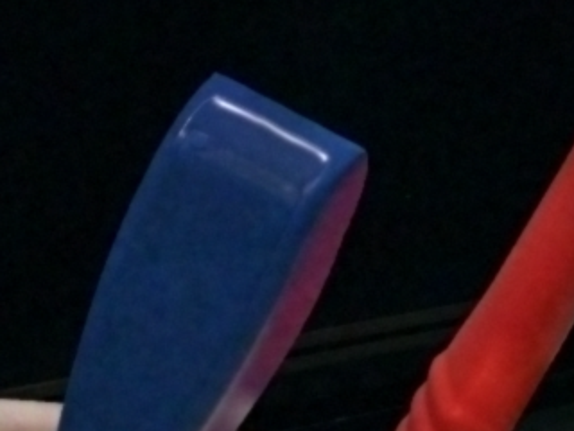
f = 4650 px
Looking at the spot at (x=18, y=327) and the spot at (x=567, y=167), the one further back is the spot at (x=18, y=327).
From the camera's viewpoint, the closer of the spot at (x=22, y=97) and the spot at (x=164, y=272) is the spot at (x=164, y=272).
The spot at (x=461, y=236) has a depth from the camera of 98.2cm.
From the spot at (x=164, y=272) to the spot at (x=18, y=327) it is 46.7cm.
